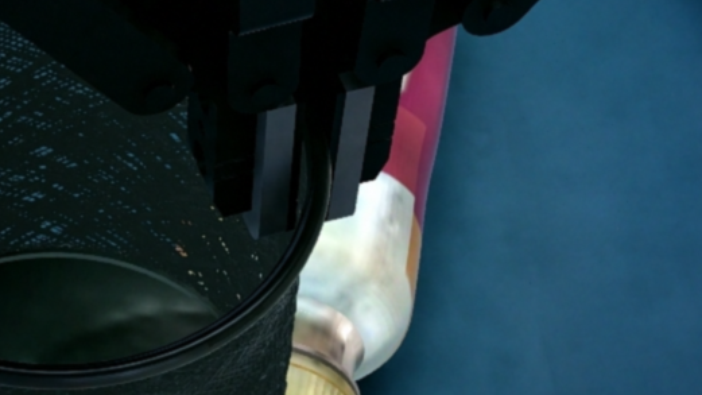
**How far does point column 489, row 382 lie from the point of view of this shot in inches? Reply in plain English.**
Its depth is about 26.9 inches.

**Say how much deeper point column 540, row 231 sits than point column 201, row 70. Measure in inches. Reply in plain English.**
Depth difference is 10.1 inches.

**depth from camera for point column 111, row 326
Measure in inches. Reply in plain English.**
Roughly 21.6 inches.

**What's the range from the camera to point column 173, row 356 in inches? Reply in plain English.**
Estimated at 17.6 inches.

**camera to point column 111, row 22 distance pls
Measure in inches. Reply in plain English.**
Roughly 16.9 inches from the viewpoint.

